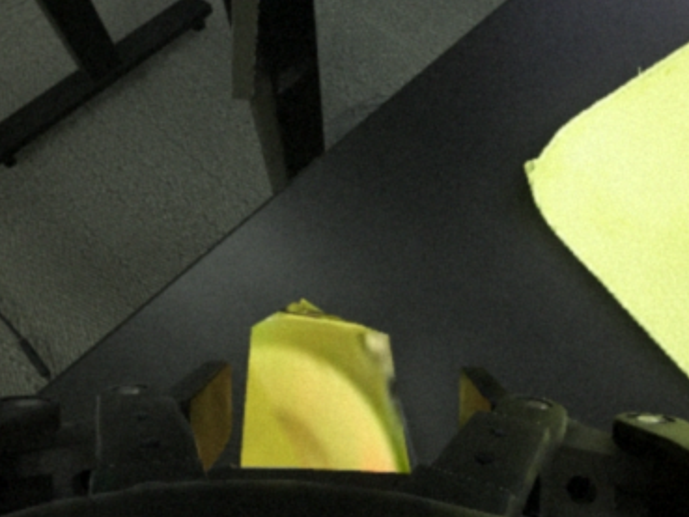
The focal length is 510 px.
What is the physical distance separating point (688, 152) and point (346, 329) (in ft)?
0.661

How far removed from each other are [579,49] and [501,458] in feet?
0.888

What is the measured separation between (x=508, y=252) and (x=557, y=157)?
0.053 meters

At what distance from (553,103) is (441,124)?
60 mm

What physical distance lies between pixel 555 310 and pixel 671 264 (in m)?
0.054

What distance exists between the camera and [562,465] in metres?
0.094

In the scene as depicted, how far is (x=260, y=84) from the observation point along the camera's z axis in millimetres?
594

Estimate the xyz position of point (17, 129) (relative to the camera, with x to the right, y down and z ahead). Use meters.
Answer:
(-0.677, -0.267, 1.086)

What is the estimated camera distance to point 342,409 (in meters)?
0.138

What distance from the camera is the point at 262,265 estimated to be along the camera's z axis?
0.223m

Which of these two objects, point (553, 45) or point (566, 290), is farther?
point (553, 45)

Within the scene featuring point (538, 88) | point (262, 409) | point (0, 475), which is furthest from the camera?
point (538, 88)

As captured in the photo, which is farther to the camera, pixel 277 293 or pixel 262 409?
pixel 277 293

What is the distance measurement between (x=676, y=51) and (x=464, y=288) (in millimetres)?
177

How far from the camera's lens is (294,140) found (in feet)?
2.273

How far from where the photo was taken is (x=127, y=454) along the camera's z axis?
0.062m

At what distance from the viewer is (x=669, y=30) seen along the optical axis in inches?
11.03

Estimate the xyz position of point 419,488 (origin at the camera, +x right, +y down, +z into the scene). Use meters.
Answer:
(0.009, 0.026, 0.058)

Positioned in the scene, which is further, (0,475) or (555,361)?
(555,361)

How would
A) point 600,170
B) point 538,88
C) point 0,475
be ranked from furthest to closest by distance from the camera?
point 538,88, point 600,170, point 0,475

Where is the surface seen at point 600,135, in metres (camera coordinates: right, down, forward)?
(0.124, -0.060, 0.246)

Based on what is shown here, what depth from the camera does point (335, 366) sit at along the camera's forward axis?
0.142 metres

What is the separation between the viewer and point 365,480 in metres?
0.075
